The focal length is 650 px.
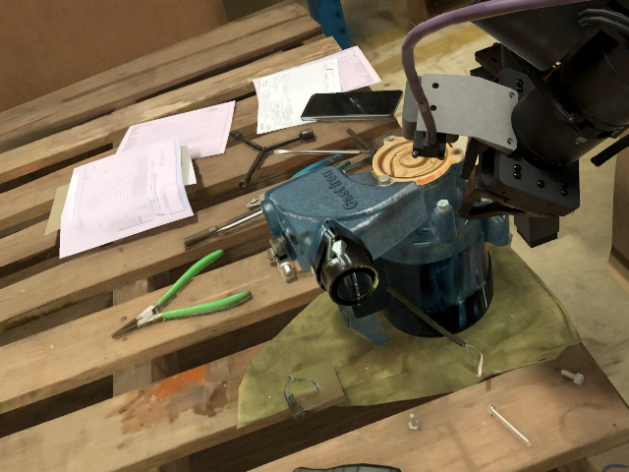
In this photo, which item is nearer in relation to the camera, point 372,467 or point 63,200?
point 372,467

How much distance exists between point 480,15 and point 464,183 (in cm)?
34.5

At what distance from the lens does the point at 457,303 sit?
64.1 cm

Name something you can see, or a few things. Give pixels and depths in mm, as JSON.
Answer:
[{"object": "small tan block", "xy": [300, 384], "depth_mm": 660}, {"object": "black smartphone", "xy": [371, 105], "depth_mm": 1052}, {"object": "green handled pliers", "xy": [150, 317], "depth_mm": 800}, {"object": "blue pump", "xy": [327, 230], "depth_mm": 524}]

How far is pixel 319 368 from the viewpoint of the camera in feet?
2.19

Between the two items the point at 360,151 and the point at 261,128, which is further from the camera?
the point at 261,128

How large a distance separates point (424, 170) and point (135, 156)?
63.0 centimetres

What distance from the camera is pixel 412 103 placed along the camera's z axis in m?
0.46

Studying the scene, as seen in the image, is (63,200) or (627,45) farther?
(63,200)

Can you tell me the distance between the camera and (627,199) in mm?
924

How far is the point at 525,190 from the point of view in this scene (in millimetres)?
435

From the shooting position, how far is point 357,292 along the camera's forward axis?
1.740 feet

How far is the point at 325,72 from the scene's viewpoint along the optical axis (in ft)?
3.92

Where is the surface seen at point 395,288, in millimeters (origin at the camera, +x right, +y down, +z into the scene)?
(81, 52, 644)

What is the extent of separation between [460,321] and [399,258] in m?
0.11

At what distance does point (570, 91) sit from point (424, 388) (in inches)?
14.19

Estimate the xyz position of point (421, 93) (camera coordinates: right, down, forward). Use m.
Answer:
(0.064, -0.086, 0.391)

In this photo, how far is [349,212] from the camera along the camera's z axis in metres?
0.56
